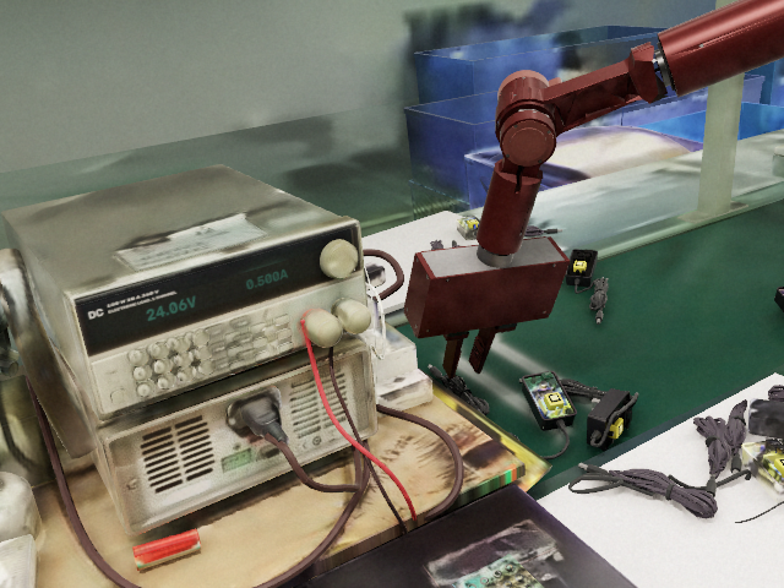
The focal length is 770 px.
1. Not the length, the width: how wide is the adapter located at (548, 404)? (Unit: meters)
0.044
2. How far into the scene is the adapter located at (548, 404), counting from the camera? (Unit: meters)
0.859
